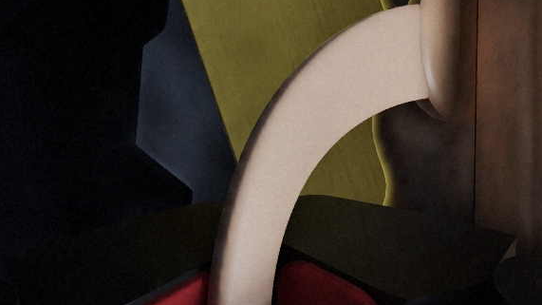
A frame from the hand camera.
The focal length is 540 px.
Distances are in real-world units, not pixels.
**Question:** Distance of point (233, 224) relative to point (171, 11)?
**Answer:** Around 1.007 m

**Question:** Point (6, 0) is how far from the camera?
**Answer:** Around 0.562 m

**Question:** Based on this photo, what's the distance between point (6, 0) and point (358, 100)?
**Answer:** Around 0.546 m

**Question:** What's the depth to point (392, 33)?
**Answer:** Around 0.134 m

**Question:** In this image, which is closer: point (171, 11) or point (539, 279)?
**Answer:** Point (539, 279)

**Question:** what is distance of point (429, 284) to the camera
**Answer:** Around 0.103 m

**Question:** Estimate the camera's range to point (233, 224).
**Answer:** Around 0.108 m

**Question:** depth of point (358, 100)
**Answer:** Around 0.128 m

